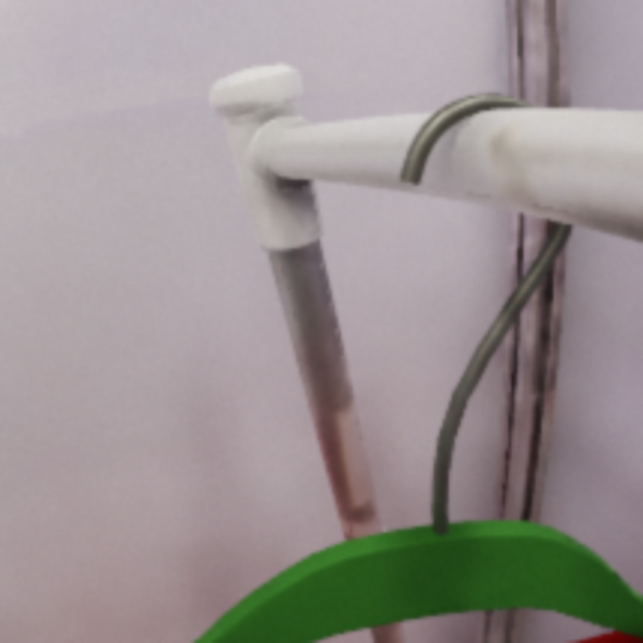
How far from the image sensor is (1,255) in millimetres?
316

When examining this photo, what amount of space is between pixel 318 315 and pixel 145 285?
0.155 meters

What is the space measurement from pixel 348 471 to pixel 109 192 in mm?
201

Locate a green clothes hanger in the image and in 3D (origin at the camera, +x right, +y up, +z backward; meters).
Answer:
[318, 605], at (-0.001, -0.056, -0.112)

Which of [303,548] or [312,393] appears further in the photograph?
[303,548]

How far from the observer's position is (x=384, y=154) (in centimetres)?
11.2

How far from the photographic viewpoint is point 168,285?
34.8 cm

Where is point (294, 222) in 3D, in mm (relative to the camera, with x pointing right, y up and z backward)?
(-9, 34, -210)

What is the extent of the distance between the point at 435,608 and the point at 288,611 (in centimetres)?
3.1

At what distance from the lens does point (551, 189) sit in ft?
0.234

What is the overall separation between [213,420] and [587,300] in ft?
0.803

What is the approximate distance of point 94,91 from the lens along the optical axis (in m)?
0.307

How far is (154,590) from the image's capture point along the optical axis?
0.402m

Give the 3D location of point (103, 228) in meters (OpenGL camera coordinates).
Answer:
(-0.121, 0.056, -0.329)

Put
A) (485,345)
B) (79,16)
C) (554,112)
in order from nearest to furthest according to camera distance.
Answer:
1. (554,112)
2. (485,345)
3. (79,16)

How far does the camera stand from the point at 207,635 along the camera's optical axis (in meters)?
0.115

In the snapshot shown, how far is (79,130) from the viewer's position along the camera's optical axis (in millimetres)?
310
